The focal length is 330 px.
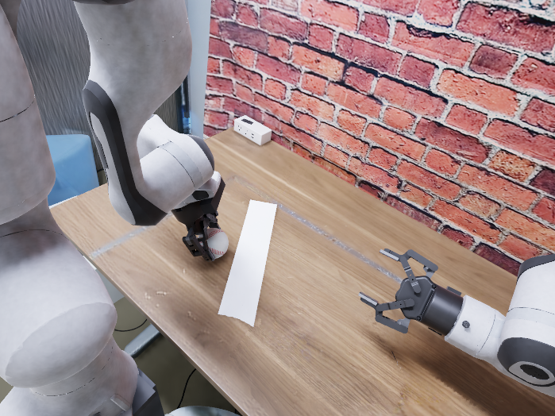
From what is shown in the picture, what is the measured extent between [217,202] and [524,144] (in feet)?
2.330

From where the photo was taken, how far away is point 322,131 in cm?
109.7

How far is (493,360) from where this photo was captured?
52.6cm

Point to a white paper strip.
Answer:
[263, 217]

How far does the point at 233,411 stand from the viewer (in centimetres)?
136.8

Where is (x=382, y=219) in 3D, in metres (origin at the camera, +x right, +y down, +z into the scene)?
(0.323, 0.033, 1.014)

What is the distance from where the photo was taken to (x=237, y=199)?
996 mm

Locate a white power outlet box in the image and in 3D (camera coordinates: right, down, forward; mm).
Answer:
(264,135), at (-47, -265, 1202)

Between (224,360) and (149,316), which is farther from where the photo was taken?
(149,316)

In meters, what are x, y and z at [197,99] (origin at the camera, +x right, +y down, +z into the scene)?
(-0.602, -0.825, 2.527)

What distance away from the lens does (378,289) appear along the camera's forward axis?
825mm

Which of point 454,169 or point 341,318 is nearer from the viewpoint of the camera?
point 341,318

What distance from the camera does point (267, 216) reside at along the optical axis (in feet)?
3.140

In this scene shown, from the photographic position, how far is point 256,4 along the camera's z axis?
99.9cm

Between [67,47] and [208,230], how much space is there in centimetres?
163.3

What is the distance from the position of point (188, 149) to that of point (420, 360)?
0.633 meters

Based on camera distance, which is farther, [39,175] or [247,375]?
[247,375]

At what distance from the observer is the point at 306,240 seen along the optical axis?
0.911 meters

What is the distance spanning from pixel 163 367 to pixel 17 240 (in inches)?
51.95
